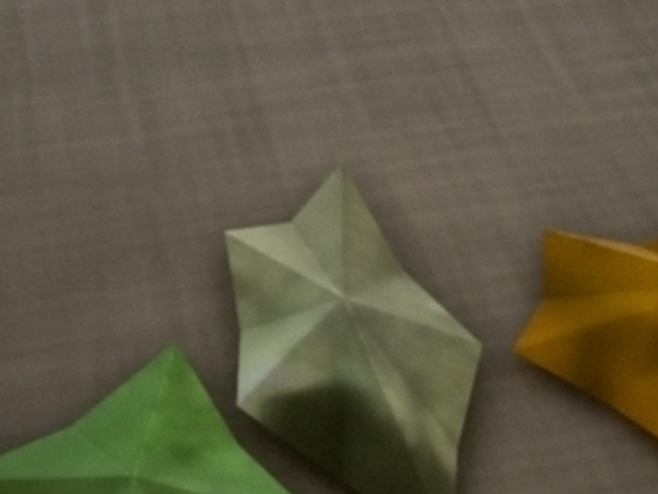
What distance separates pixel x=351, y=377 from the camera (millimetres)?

347

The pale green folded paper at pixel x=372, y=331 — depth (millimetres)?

355

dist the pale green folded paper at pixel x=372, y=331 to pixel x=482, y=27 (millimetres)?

160

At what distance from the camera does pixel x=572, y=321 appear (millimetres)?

369

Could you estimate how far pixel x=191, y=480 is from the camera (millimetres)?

330

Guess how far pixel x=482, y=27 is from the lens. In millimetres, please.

482

